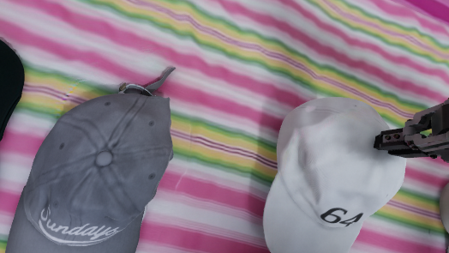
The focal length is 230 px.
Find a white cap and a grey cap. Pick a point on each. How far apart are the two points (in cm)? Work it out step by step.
White cap: pixel (319, 162), depth ≈ 31.2 cm
Grey cap: pixel (106, 155), depth ≈ 24.0 cm
Offset in the image plane ≈ 25.2 cm
Depth offset = 31.2 - 24.0 = 7.2 cm
Total distance = √(offset in the image plane² + depth offset²) = √(25.2² + 7.2²) = 26.2 cm
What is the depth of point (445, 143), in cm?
21.6
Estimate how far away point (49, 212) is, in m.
0.236
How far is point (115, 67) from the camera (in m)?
0.382
